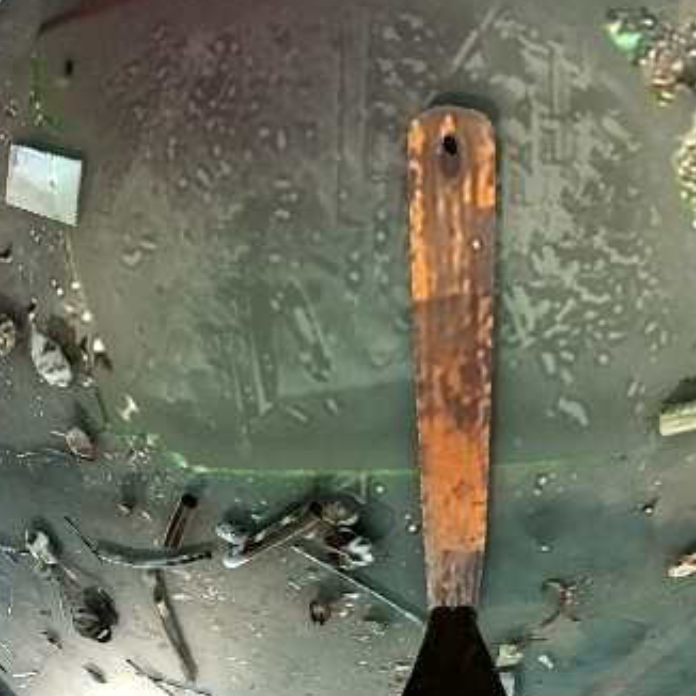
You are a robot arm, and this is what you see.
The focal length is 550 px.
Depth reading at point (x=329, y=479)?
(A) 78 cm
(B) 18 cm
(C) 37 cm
(B) 18 cm
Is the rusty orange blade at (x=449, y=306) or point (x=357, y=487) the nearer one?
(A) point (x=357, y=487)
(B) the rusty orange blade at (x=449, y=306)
(B) the rusty orange blade at (x=449, y=306)
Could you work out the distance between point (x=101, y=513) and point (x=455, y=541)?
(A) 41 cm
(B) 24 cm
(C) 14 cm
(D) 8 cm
(C) 14 cm
